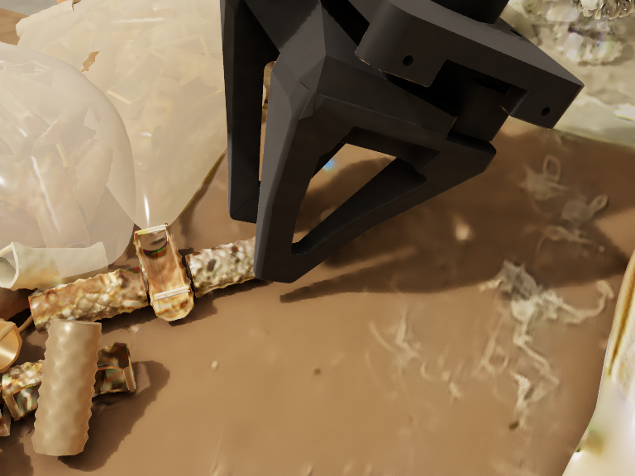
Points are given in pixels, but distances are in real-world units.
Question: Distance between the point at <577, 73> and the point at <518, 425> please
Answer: 222 millimeters or so.

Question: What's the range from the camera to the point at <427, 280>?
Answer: Approximately 246 millimeters.

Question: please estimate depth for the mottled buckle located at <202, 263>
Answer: Somewhere near 232 millimeters.

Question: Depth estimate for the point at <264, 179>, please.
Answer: Approximately 199 millimeters.

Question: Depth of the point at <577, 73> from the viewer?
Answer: Its depth is about 359 millimeters.

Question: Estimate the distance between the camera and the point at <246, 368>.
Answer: Maybe 219 millimeters.

